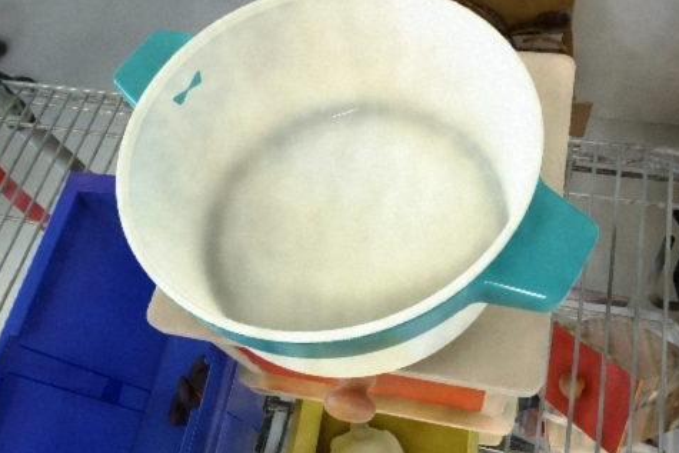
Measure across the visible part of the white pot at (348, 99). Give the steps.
Real span: about 12.4 cm
Opposite edges: (134, 253), (538, 102)
Apparent span = sqrt((538 - 134)^2 + (253 - 102)^2) = 431 px
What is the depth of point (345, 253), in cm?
21.2
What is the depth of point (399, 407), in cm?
28.9
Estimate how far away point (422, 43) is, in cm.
19.6
